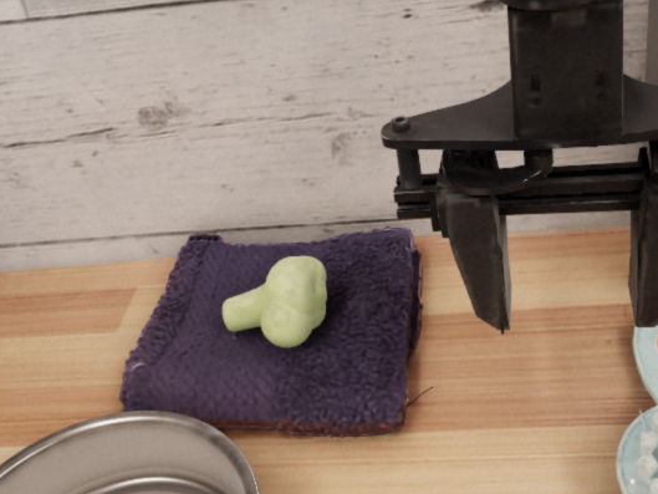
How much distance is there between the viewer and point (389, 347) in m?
0.317

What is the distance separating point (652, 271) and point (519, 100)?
6.4 centimetres

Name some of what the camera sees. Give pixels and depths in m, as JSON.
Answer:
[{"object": "green toy broccoli", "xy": [289, 299], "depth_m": 0.316}]

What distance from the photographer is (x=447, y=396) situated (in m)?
0.306

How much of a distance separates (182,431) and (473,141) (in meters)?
0.131

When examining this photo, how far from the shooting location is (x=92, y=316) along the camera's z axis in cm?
38.1

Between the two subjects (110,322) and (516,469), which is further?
(110,322)

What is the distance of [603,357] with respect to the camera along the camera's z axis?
30.8 centimetres

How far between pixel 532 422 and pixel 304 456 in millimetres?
79

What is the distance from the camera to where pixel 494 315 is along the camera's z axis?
0.258m

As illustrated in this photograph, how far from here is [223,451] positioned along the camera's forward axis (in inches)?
10.46

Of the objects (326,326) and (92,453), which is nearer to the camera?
(92,453)

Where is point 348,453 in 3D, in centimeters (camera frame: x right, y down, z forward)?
(0.7, 7.0, 29.3)

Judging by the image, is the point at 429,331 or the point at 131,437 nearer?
the point at 131,437

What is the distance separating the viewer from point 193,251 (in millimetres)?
389

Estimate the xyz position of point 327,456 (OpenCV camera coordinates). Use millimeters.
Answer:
(0, 71, 294)

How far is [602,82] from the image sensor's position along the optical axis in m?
0.210

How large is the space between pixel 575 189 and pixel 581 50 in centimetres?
4.4
